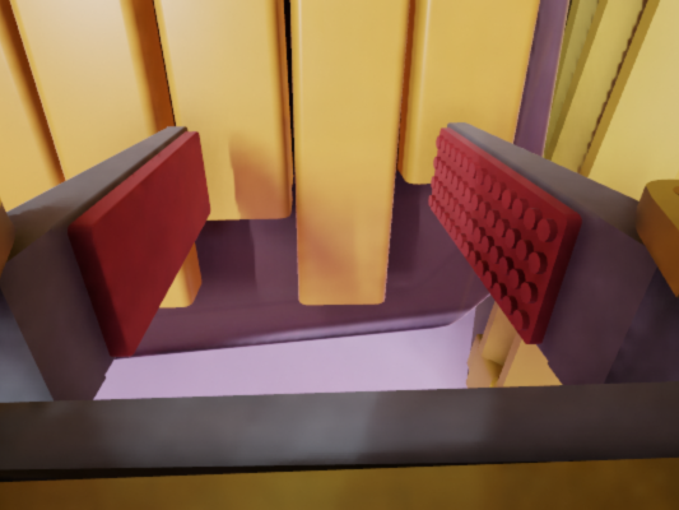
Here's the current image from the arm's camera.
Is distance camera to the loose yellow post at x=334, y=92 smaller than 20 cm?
yes
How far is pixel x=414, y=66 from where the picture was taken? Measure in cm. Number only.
11.6
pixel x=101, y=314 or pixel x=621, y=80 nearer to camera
pixel x=101, y=314
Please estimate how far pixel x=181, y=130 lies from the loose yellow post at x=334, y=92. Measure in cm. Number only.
4.6
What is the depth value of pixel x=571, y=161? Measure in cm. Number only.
18.4
